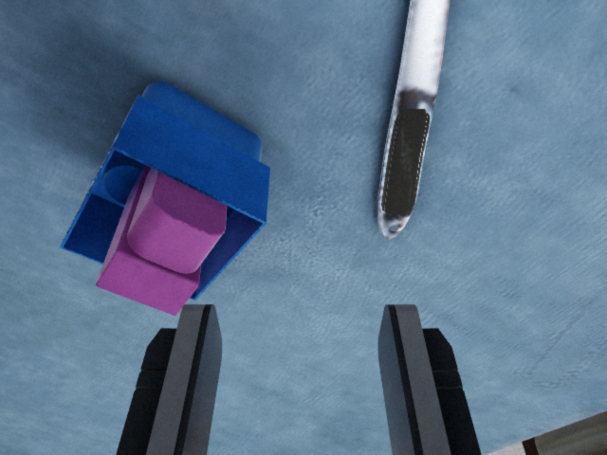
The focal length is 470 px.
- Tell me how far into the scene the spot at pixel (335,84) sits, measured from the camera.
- about 20.7 centimetres
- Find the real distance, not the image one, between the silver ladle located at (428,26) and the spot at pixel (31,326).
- about 32.5 centimetres
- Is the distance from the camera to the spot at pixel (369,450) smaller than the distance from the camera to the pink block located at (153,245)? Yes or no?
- no
